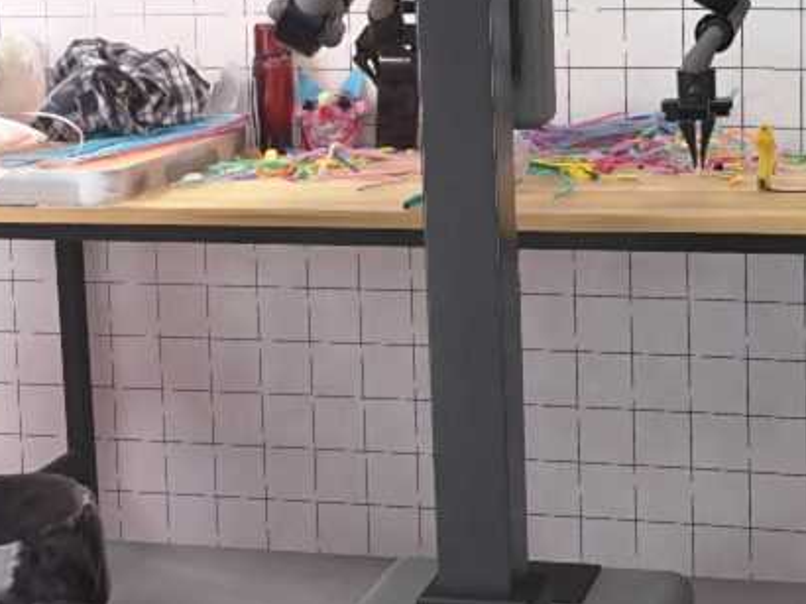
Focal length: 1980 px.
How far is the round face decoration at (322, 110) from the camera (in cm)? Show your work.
Actual span ≈ 12.7 cm
Opposite edges: (297, 113), (367, 105)
Span in pixels = √((367 - 297)² + (113 - 105)²) = 70 px
Depth = focal length × actual span / span in pixels = 1980 × 12.7 / 70 = 359.2 cm
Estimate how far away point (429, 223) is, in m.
2.56
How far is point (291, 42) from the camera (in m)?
2.85
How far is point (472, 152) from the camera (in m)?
2.54
